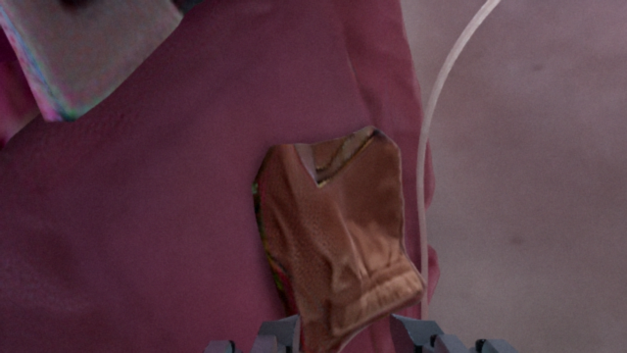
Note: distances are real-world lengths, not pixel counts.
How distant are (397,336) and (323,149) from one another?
0.141m

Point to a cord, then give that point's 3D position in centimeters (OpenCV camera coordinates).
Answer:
(431, 102), at (8.9, -5.6, 39.0)

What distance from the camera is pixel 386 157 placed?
0.388 meters

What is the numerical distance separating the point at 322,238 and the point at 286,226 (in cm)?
2.3

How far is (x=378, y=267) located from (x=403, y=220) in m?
0.068

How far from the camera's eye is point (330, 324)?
300 mm

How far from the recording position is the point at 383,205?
0.391 m

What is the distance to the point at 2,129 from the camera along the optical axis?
0.456 feet

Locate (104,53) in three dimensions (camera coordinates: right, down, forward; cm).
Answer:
(-4.9, -2.9, 12.3)

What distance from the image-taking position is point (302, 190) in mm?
286

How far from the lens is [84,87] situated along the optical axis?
0.118m

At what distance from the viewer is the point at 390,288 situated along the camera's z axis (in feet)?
1.145

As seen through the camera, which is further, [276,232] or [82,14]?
[276,232]

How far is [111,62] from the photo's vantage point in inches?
4.91

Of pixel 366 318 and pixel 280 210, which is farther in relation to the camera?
pixel 366 318

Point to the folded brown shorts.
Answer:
(304, 194)

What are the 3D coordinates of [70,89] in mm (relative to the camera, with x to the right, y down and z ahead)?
(-54, -19, 114)

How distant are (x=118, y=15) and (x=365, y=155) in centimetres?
25.9
